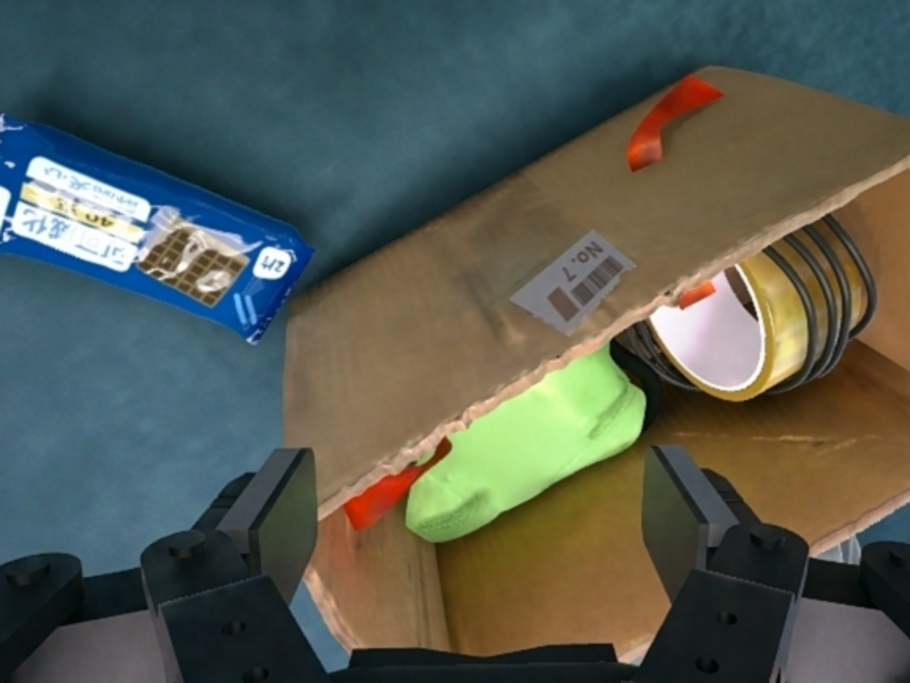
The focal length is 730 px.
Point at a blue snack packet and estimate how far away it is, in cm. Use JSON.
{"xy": [30, 198], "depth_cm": 26.7}
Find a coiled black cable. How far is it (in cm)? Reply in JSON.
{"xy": [825, 367], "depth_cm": 29.8}
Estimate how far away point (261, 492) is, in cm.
12.4
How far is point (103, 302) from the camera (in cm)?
31.7
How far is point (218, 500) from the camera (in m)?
0.13
